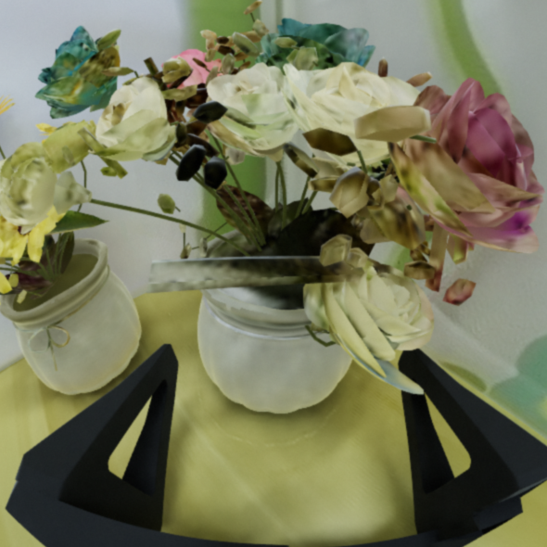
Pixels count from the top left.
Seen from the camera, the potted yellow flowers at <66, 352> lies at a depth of 0.132 m.
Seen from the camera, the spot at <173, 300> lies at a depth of 0.238 m.
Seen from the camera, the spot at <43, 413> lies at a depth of 0.139 m.
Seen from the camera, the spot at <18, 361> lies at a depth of 0.174 m.
